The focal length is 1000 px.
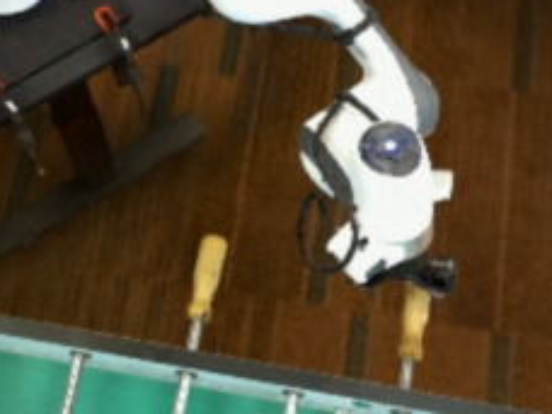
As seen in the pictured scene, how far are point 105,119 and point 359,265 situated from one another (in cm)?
133.0

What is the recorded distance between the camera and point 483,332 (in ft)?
7.423

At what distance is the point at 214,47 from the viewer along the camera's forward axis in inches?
97.62

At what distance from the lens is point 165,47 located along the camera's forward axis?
247.4cm

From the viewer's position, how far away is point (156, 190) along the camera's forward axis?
2.344 meters

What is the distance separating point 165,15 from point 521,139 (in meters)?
1.104

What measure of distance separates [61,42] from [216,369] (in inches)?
24.35

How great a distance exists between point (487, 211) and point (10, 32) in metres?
1.221

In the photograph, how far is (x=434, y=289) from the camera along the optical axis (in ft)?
4.369

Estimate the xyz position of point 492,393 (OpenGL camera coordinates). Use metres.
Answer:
(0.477, -0.411, -2.216)

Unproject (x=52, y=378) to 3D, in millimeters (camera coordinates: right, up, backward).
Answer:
(-323, -248, -1439)

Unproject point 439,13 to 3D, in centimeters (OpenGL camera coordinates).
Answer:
(41.1, 48.7, -254.2)

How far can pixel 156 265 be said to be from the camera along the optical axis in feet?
7.484

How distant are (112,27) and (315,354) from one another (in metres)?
0.943

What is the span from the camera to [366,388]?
134.6 cm

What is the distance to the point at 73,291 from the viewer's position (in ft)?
7.384

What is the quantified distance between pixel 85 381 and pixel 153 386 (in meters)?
0.098

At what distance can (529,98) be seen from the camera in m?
2.471
